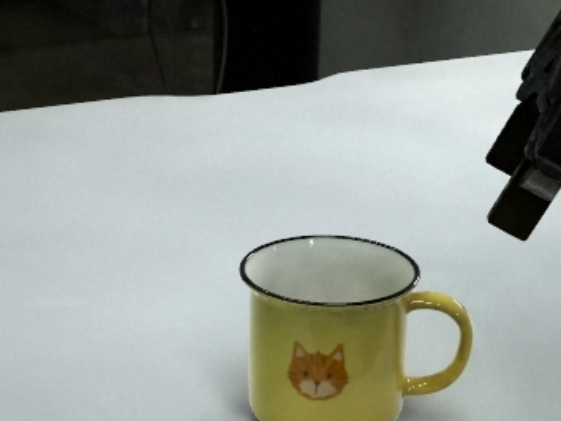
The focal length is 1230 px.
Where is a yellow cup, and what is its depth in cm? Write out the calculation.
Pixel: (312, 326)
Endpoints: (248, 345), (473, 326)
Size in pixels = sqrt((473 - 248)^2 + (345 - 326)^2) = 226 px
True size: about 12.0 cm
Depth = focal length * true size / size in pixels = 1230 * 12.0 / 226 = 65.3 cm
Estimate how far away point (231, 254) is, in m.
0.902
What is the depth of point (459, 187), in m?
1.050
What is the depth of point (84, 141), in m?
1.149
